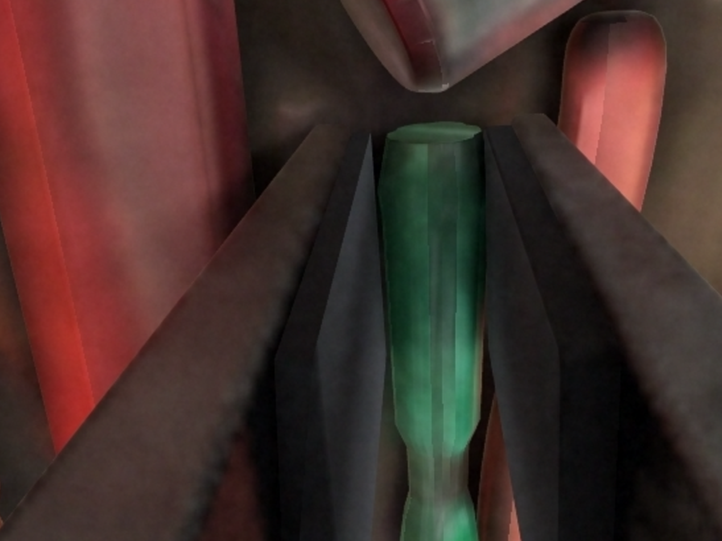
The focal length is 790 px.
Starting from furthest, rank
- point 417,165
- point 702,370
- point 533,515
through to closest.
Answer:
point 417,165
point 533,515
point 702,370

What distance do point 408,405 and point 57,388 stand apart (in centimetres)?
4.0

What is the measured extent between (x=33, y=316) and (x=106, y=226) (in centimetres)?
1.5

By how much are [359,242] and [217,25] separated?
0.077ft

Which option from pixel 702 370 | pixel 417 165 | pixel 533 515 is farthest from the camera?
pixel 417 165

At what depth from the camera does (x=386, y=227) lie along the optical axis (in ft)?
0.295

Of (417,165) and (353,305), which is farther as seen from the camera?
(417,165)

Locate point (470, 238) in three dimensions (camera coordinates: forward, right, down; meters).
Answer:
(0.088, 0.012, -0.004)

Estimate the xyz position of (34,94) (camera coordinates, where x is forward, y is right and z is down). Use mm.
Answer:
(64, -26, -14)

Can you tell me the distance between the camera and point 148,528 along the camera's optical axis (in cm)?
2.9

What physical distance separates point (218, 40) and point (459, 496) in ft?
0.218

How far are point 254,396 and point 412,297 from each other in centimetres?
5.4

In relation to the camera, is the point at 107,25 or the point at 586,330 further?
the point at 107,25

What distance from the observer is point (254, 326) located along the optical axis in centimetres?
4.3

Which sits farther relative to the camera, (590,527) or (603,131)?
(603,131)

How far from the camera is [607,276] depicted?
0.045 m

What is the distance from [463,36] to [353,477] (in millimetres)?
38

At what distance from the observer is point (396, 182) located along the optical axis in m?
0.086

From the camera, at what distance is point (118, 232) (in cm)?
7.0

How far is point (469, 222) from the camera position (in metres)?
0.087

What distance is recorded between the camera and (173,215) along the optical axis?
0.233 ft

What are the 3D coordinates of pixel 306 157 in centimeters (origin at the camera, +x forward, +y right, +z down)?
(7.4, -0.5, -1.1)

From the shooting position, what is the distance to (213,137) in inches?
2.81
